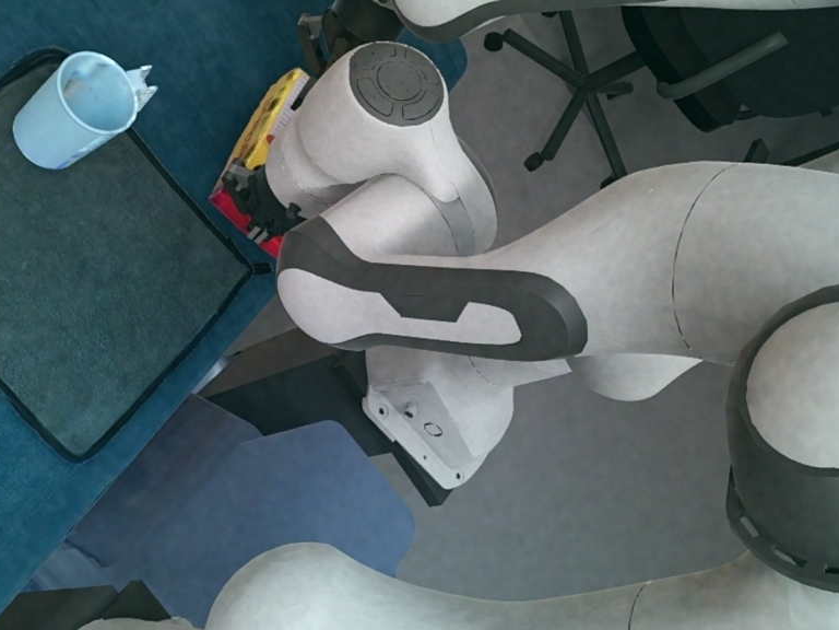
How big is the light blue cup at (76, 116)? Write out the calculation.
Real span ≈ 12.0 cm
Edge pixels: (35, 163), (120, 67)
Span in pixels = √((120 − 35)² + (163 − 67)²) = 128 px
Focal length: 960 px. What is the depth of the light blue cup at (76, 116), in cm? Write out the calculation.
Distance from the camera = focal length × real span ÷ span in pixels = 960 × 12.0 ÷ 128 = 90.0 cm
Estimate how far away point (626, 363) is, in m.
0.786
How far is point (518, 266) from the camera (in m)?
0.550
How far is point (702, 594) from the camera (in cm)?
41.9
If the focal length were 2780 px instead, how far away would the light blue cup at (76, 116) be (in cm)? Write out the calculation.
Distance from the camera = focal length × real span ÷ span in pixels = 2780 × 12.0 ÷ 128 = 260.6 cm
